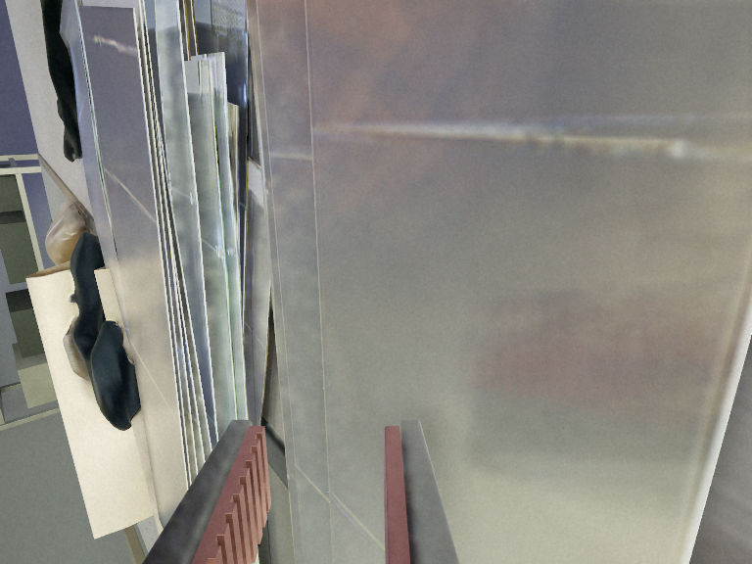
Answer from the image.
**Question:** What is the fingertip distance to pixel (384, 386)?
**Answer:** 2.8 centimeters.

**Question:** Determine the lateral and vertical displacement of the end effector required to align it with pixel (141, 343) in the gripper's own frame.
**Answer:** Left: 13.2 centimeters and down: 5.9 centimeters.

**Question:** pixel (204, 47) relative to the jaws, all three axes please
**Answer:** Left: 6.3 centimeters, up: 9.8 centimeters and forward: 14.2 centimeters.

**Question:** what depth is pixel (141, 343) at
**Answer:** 28.8 centimeters.

